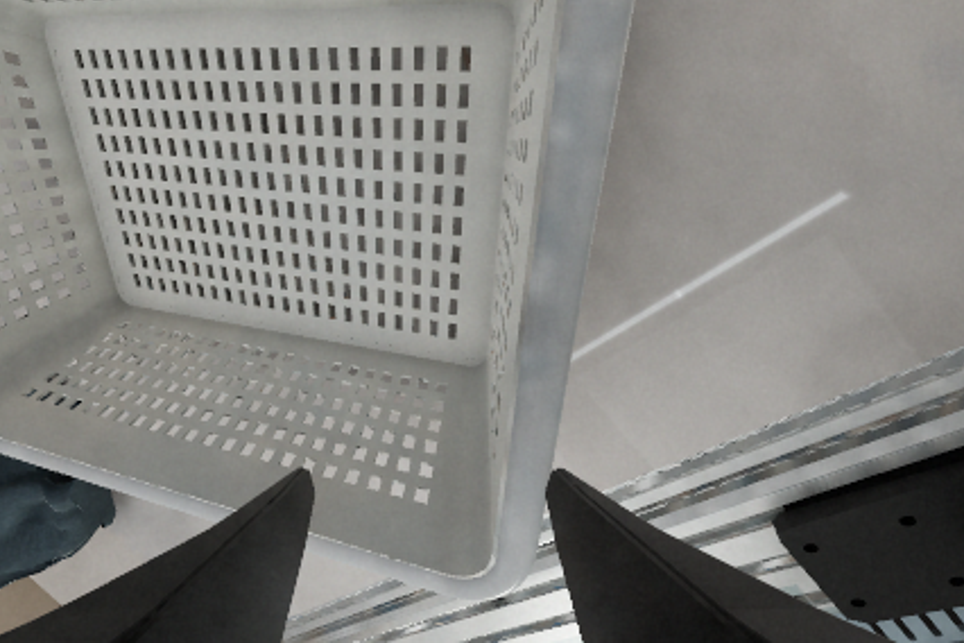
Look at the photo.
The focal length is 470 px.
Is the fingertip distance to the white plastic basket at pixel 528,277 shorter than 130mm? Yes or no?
Yes.
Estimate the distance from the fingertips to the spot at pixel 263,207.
199mm.
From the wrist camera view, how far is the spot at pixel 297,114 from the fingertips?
194mm.
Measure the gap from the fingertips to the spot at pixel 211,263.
230mm.
